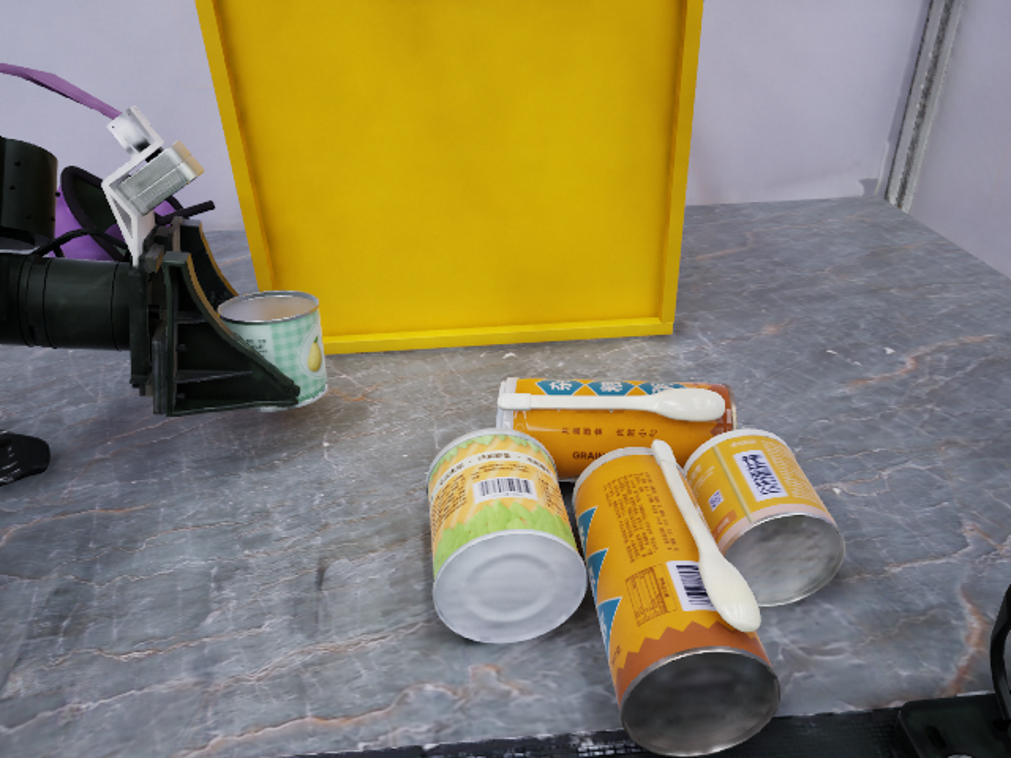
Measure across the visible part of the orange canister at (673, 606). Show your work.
True size ≈ 14.7 cm
Endpoints: (632, 455), (714, 752)
Size in pixels = √((714 - 632)² + (752 - 455)²) = 308 px
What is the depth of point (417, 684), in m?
0.37
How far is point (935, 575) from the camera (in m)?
0.42
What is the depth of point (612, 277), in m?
0.65
